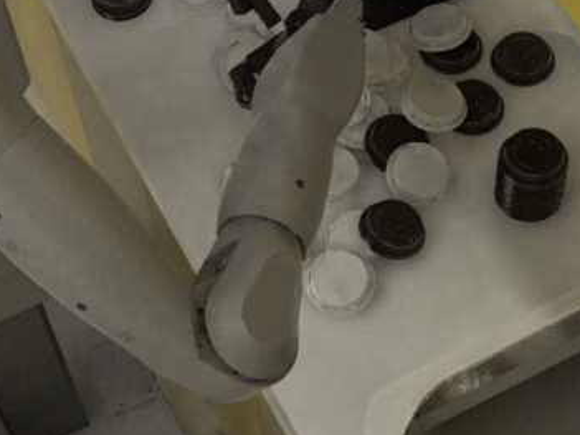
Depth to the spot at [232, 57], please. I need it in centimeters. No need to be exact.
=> 210 cm.
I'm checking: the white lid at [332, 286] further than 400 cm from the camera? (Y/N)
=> N.
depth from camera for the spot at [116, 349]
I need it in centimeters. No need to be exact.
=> 265 cm.
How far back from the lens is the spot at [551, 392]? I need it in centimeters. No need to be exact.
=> 202 cm.
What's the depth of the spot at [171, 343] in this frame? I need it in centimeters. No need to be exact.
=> 149 cm.
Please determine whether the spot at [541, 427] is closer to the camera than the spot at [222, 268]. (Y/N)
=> N.
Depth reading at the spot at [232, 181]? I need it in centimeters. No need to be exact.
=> 164 cm.
